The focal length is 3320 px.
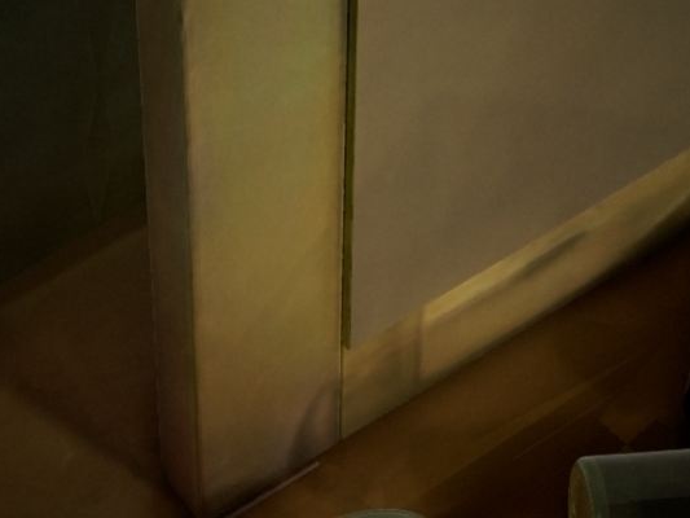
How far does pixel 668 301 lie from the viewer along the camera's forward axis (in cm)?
93.8

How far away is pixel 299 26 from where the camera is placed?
75.7cm

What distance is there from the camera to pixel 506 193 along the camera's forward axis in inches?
33.99

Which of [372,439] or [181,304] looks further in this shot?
[372,439]

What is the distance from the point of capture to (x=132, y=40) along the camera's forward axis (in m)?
0.930

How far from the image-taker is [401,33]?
780 mm

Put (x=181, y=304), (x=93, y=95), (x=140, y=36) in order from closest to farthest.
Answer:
(x=140, y=36) → (x=181, y=304) → (x=93, y=95)

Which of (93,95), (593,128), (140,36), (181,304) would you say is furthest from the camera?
(93,95)

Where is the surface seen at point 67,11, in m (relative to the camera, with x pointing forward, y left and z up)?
(0.898, 0.075, 0.067)

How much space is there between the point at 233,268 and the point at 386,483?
0.372 feet

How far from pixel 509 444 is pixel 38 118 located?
0.160 metres

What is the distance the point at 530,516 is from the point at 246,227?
0.470 ft

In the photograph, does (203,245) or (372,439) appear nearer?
(203,245)

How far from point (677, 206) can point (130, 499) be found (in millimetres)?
177

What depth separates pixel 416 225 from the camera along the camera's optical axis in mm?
845

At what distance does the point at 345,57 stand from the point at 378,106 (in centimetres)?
2.2

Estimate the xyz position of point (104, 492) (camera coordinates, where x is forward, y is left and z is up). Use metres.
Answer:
(0.890, 0.065, -0.063)

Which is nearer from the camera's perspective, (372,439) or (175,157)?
(175,157)

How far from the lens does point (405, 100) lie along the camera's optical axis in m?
0.802

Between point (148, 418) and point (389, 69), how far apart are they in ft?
0.521

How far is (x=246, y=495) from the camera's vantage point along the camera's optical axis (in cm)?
89.1

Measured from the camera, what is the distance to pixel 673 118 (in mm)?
893

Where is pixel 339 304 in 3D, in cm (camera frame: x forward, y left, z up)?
(85.4, 0.1, -1.2)
